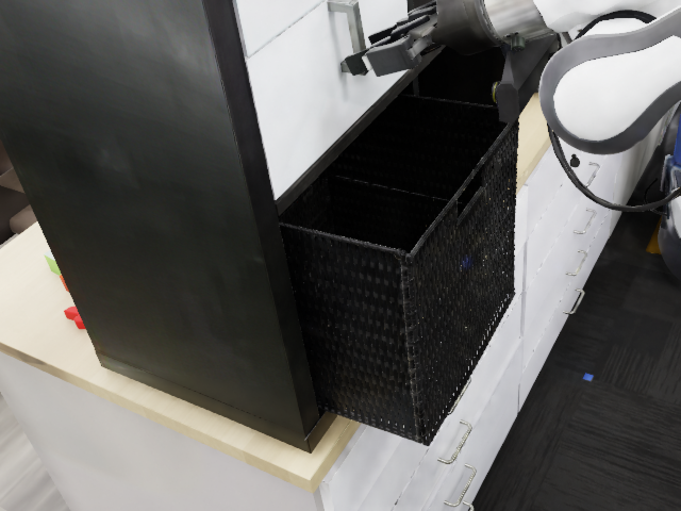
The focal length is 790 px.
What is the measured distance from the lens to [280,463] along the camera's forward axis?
3.503 ft

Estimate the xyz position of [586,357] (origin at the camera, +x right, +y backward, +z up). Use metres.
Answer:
(0.710, -2.273, -0.293)

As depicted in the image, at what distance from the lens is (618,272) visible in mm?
2533

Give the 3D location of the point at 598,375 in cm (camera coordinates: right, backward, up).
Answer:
(72.5, -221.6, -33.6)

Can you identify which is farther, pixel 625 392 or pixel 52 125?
pixel 625 392

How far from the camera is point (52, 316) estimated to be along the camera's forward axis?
1.369 meters

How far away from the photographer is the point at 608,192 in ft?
7.570

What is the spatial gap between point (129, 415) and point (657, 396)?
1463mm

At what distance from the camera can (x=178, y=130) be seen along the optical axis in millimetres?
797

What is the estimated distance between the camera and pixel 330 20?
856mm

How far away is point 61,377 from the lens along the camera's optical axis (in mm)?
1285

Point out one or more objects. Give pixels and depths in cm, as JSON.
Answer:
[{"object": "counter drawer", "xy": [577, 223], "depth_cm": 200.3}]

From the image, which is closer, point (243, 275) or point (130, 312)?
point (243, 275)

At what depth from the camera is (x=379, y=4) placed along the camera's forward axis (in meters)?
0.940

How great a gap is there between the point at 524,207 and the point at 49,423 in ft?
3.392

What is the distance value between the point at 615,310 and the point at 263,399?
1654 mm

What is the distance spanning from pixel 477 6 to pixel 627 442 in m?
1.599
